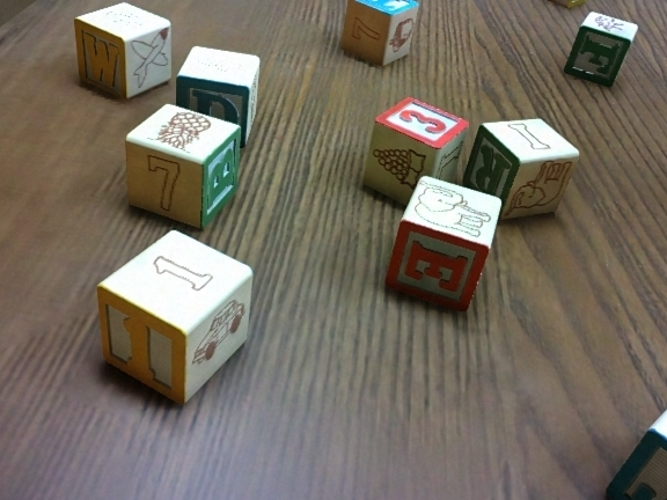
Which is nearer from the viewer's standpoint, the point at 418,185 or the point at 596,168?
the point at 418,185

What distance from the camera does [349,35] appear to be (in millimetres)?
386

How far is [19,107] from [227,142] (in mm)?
114

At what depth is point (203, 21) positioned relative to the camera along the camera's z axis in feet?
1.31

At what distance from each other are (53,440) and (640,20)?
0.51 m

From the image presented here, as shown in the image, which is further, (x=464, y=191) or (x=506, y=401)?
(x=464, y=191)

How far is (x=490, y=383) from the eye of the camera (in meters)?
0.21

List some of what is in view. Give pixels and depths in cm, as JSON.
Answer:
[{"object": "red topped block", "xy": [412, 125], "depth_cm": 27.1}, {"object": "alphabet block", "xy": [457, 227], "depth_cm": 22.1}]

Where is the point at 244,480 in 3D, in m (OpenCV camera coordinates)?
(-0.023, 0.059, 0.174)

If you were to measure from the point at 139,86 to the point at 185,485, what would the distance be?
0.20m

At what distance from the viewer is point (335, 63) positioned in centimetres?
38.0

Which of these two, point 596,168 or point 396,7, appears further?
point 396,7

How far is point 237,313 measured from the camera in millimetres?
194

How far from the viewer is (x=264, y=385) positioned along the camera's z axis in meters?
0.20

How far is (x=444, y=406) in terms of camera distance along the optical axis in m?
0.20

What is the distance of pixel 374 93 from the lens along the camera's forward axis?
0.36 meters

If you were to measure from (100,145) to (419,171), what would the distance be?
5.18 inches

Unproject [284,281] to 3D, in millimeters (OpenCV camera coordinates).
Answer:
(-17, 11, 234)
